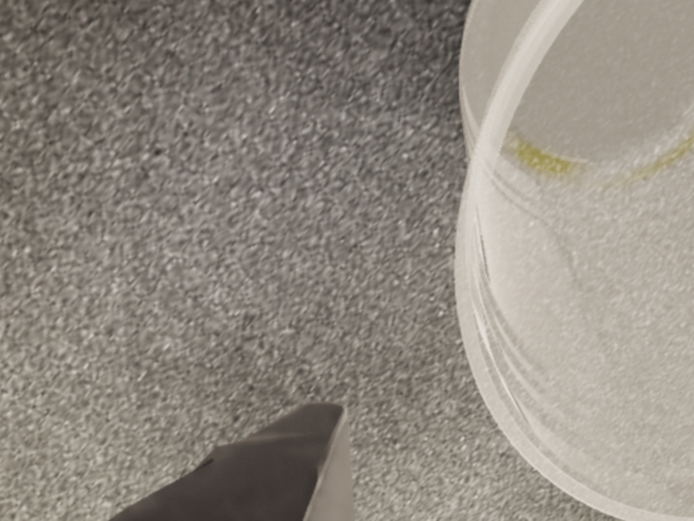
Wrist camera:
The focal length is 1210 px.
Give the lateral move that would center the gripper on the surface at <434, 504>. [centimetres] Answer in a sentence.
Lining my fingers up with the surface at <434, 504> takes a sideways move of 1.2 centimetres to the left.
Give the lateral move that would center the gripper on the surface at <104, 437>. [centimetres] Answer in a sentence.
Lining my fingers up with the surface at <104, 437> takes a sideways move of 7.2 centimetres to the left.
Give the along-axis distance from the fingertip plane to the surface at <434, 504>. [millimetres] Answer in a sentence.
The forward offset of the surface at <434, 504> from the gripper's fingertips along the approach axis is 127 millimetres.
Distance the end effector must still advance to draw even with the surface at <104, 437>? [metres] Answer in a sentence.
The approach-axis offset between the TCP and the surface at <104, 437> is 0.110 metres.
